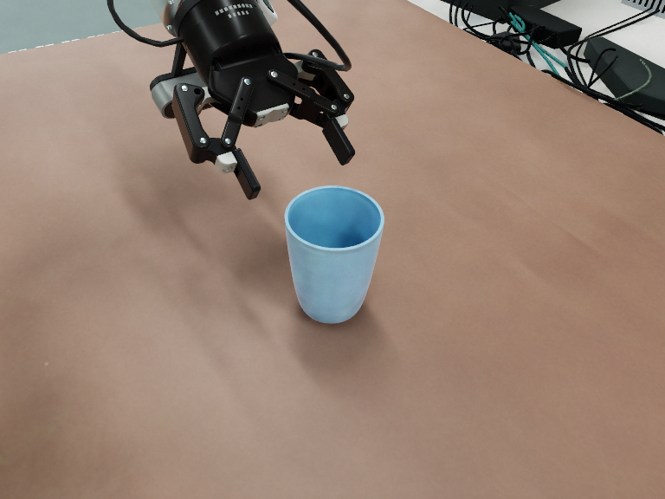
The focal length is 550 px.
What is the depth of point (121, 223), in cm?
57.8
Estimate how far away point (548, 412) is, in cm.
43.5
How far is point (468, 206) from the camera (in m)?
0.619
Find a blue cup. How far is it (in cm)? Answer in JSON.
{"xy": [328, 255], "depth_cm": 41.2}
